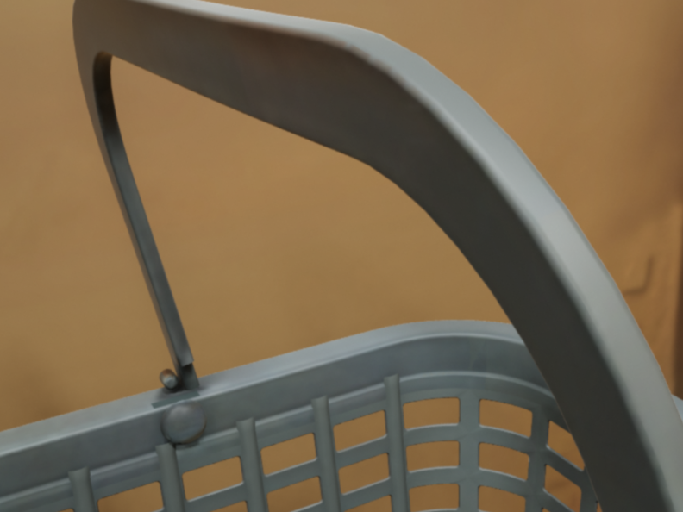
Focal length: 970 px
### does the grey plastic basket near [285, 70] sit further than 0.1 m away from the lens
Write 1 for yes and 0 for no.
1

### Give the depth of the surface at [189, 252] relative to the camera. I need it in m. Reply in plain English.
The depth of the surface at [189, 252] is 0.487 m.

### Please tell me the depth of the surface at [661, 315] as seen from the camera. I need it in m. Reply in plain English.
The depth at the surface at [661, 315] is 0.645 m.

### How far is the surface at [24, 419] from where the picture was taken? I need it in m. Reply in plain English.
The camera sees the surface at [24, 419] at a depth of 0.477 m.

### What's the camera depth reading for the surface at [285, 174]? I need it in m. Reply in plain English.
In this image, the depth of the surface at [285, 174] is roughly 0.497 m.

